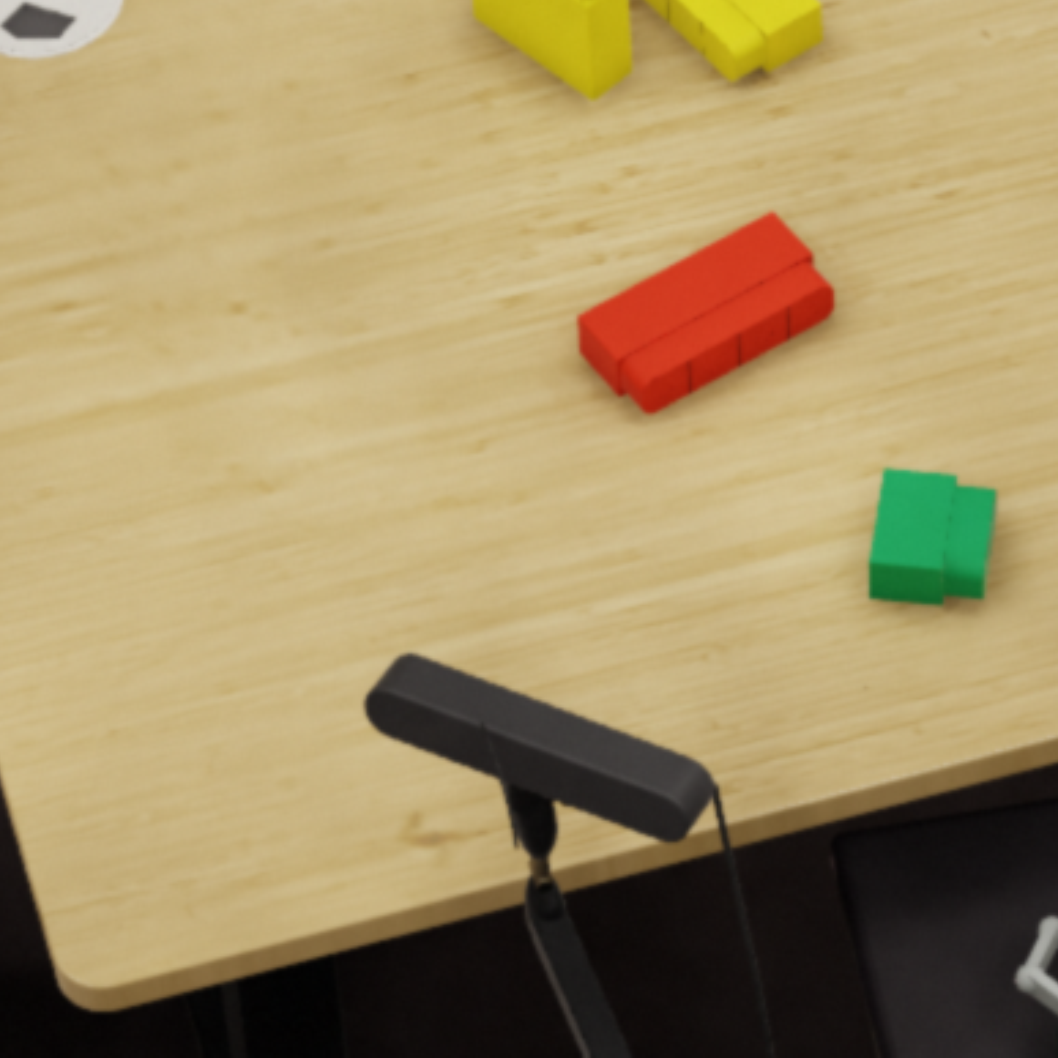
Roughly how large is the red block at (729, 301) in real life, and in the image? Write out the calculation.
Physical size ≈ 13.2 cm
Edge pixels: (598, 373), (814, 256)
Size in pixels = √((814 - 598)² + (373 - 256)²) = 246 px
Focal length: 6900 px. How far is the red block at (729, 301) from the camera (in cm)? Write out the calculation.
Distance = focal length · physical size / size in pixels = 6900 · 13.2 / 246 = 370.2 cm
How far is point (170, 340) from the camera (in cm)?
367.7
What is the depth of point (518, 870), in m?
3.430
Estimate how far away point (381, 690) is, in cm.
326.0
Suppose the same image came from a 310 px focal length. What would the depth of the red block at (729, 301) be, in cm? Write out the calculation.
Distance = focal length · physical size / size in pixels = 310 · 13.2 / 246 = 16.6 cm
